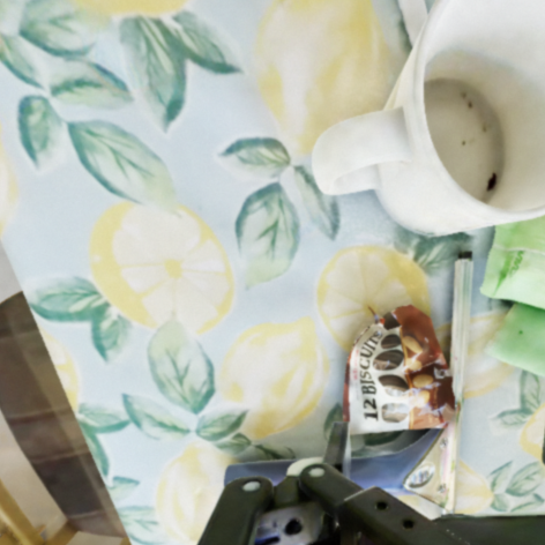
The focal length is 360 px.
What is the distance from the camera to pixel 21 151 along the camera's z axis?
0.830 feet

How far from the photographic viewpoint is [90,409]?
0.827 feet

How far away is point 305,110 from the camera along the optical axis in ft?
0.778

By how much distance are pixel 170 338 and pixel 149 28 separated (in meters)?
0.155

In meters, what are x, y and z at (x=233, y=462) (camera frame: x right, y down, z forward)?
(-0.024, 0.137, 0.242)

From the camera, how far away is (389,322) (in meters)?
0.222

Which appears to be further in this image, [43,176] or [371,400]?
[43,176]

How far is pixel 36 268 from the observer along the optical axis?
0.254 m

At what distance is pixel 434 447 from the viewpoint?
203mm

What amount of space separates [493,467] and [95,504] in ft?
1.961

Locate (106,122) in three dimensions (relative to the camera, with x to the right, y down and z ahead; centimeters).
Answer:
(-7.1, -6.2, 24.8)

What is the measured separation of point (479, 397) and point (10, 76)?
1.032 feet

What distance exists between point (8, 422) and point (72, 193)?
1.621 ft

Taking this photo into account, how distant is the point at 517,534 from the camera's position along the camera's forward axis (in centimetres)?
5.9

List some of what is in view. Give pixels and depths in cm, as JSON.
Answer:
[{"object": "light green packet", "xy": [535, 262], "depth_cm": 19.4}, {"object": "white mug", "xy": [484, 106], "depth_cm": 21.4}, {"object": "chair", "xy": [69, 462], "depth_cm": 57.4}, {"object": "brown snack packet", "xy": [405, 381], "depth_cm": 19.5}]

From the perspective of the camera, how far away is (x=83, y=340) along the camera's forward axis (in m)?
0.252
